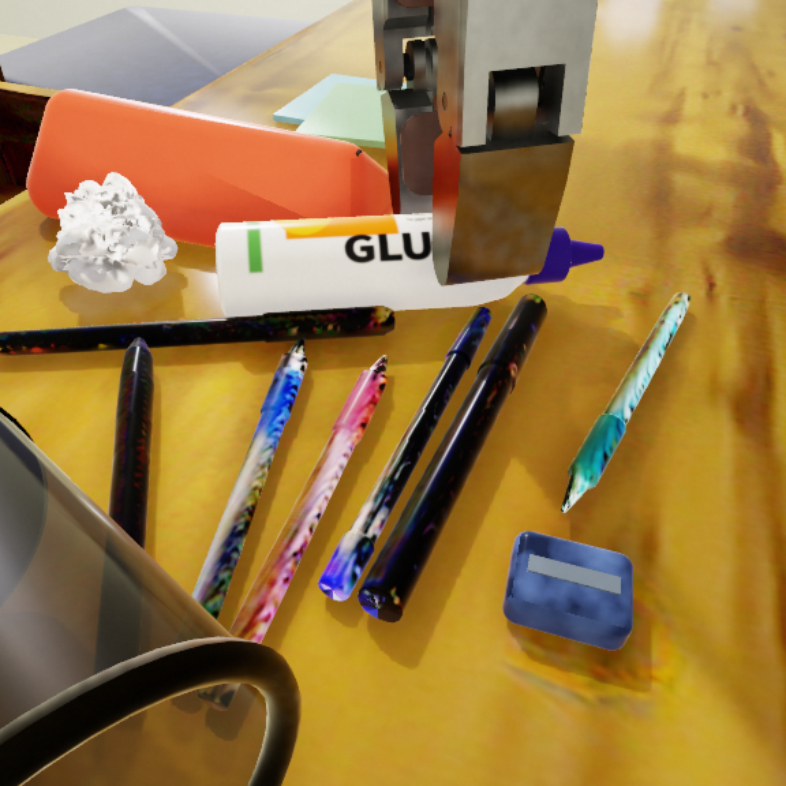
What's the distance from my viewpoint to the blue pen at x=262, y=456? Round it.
21 centimeters
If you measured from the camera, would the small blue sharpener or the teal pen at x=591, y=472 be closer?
the small blue sharpener
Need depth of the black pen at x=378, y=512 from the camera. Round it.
19 centimeters
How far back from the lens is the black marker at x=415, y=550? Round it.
17 centimeters
